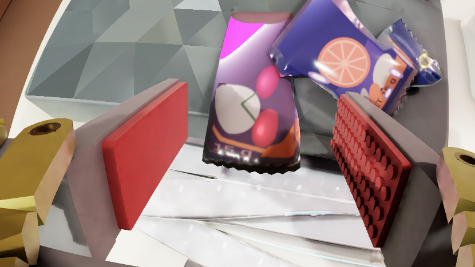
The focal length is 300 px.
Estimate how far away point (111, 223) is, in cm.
5.6
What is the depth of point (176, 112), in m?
0.090
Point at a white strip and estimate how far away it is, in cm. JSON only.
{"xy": [233, 194], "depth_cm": 16.6}
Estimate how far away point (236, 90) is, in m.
0.129
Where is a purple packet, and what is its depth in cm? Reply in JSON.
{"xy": [264, 104], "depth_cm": 12.7}
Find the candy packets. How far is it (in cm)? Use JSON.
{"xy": [352, 62], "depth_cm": 13.0}
